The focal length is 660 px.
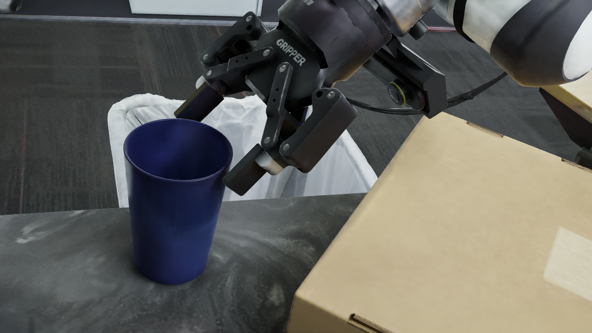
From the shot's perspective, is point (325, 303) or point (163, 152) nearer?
point (325, 303)

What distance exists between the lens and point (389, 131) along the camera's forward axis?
2.445 meters

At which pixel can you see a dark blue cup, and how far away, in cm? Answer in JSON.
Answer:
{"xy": [165, 230], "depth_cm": 49.7}

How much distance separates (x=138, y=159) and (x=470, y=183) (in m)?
0.290

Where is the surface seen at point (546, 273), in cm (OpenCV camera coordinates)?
(19.4, 8.2, 50.9)

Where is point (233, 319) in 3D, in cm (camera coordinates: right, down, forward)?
(-5.0, 12.2, 52.4)

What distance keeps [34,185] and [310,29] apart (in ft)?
5.322

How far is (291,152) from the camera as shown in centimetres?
44.8

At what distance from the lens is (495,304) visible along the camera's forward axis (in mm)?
472

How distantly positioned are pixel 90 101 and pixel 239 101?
1.352 metres

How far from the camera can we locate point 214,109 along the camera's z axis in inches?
41.84

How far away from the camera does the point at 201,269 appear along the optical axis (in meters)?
0.551

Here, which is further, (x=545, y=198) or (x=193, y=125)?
(x=545, y=198)

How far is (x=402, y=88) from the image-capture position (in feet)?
1.726

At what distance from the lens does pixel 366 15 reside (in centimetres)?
46.6

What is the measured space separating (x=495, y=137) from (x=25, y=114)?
6.076 feet

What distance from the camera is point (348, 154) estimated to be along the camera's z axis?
3.364 ft

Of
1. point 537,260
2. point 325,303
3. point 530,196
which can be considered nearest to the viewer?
point 325,303
